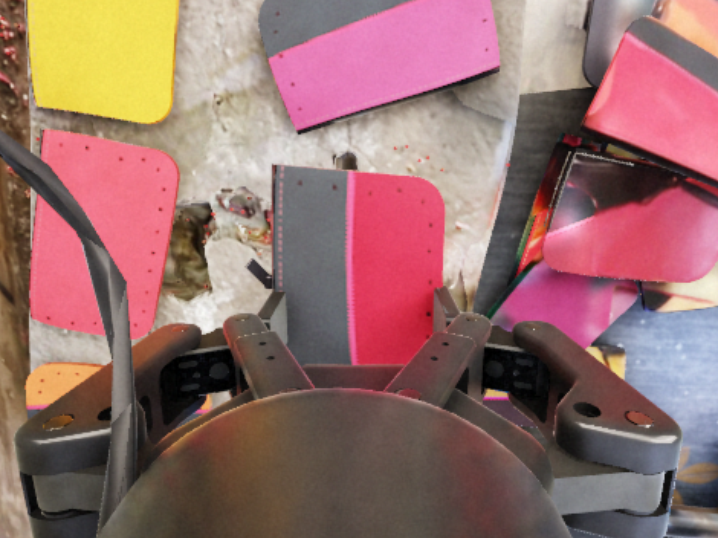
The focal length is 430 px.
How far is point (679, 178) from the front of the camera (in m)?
0.23

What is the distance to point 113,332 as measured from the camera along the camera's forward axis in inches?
3.76

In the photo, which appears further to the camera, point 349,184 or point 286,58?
point 286,58

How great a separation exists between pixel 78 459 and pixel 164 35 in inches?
7.92

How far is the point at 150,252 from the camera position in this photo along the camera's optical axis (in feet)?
0.82

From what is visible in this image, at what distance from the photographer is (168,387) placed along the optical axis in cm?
14.3

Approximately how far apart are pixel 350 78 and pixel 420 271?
107 millimetres

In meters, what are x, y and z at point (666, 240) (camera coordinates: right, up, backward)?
(0.186, 0.018, -0.255)

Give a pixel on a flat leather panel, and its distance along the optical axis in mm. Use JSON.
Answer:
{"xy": [608, 194], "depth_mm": 239}

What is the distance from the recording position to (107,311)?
0.313 ft

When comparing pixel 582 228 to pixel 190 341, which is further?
pixel 582 228

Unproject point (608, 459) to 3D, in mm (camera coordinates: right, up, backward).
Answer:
(52, -39, -92)

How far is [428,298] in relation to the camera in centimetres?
18.5

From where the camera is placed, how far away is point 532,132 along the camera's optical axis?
269mm

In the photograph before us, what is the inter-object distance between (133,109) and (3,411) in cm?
24.7

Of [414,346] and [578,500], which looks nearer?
[578,500]

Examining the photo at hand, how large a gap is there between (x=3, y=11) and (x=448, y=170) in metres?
0.27

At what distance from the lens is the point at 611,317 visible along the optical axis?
0.29 metres
